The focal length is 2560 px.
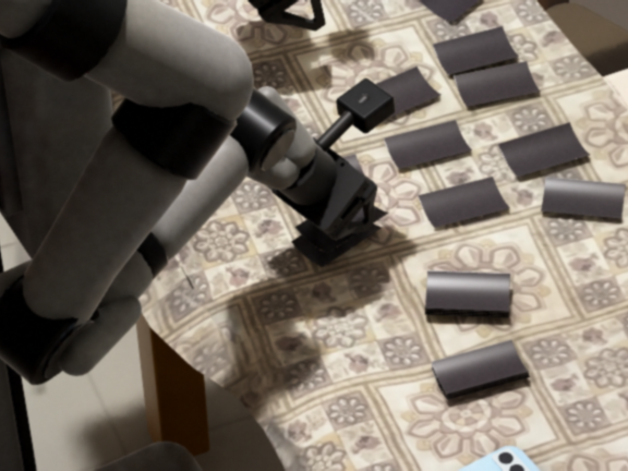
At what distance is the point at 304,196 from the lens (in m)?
2.430

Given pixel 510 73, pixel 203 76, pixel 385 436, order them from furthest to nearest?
1. pixel 510 73
2. pixel 385 436
3. pixel 203 76

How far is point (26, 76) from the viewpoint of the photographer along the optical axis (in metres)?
2.154

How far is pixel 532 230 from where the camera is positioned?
2.571 m

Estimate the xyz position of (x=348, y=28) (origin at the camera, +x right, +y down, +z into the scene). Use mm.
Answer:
(37, -224, 2767)

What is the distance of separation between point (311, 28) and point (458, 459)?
55.6cm

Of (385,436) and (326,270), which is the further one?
(326,270)

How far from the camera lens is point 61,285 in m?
2.135

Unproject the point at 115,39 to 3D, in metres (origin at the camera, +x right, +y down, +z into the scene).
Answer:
(-0.157, -0.155, 2.017)

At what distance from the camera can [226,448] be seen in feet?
10.931

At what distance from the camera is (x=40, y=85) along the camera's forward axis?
2.166m

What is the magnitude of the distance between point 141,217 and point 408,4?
76.1 centimetres

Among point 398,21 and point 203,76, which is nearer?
point 203,76

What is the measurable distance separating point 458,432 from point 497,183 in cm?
33.8

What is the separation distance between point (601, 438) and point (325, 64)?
22.74 inches

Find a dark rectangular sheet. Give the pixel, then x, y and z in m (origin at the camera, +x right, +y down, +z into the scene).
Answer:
(603,196), at (0.294, -0.039, 2.597)

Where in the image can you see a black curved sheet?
[465, 56]

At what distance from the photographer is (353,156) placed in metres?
2.636

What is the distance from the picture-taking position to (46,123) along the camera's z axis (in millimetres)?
2199
